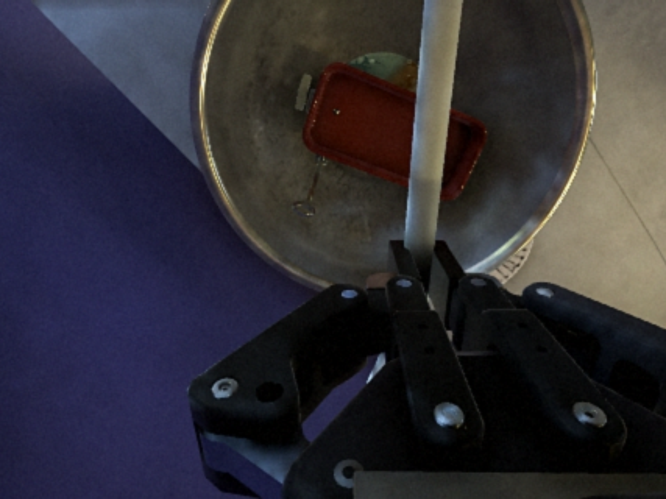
**Check whether the wooden spoon at (434, 145) lies at a greater depth than point (172, 306). Answer yes or no.**
No.

**what is distance of point (343, 487) to the camera
Give it in mm.**
63mm.

**whats closer to the camera point (515, 373) or point (92, 348)**
Point (515, 373).

**depth check: point (412, 75) beyond point (233, 357)? Answer yes or no.**
Yes.

**Report the depth value at point (142, 392). Give it in mm.**
178mm.

**Estimate the distance that separates point (142, 392) and the wooden spoon at (434, 145). Give it in mm.**
163mm.

